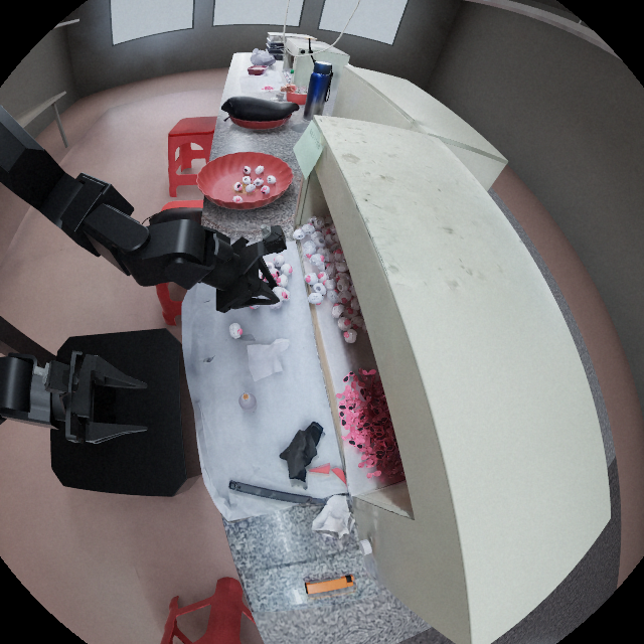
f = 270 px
Is the camera more than 3000 millimetres away from the point at <154, 201>?
Options: Yes | No
Answer:
No
Is the camera more than 2000 millimetres away from the red stool @ <225, 593>?
Options: No | Yes
Answer:
No
Is the camera more than 550 millimetres away from the black rag @ <296, 453>?
Options: Yes | No
Answer:
No
Is the camera more than 670 millimetres away from the crumpled white tissue @ <336, 521>?
Options: Yes | No
Answer:
No
Is the camera more than 100 millimetres away from the large beige box @ <493, 500>?
Options: No | Yes
Answer:
Yes
Is the camera more than 800 millimetres away from the green note @ <308, 156>?
Options: Yes | No
Answer:
No
Along the viewing direction, how far away is the point at <94, 283>?
Options: 592 millimetres | 151 millimetres | 299 millimetres | 1174 millimetres
Answer:
1174 millimetres
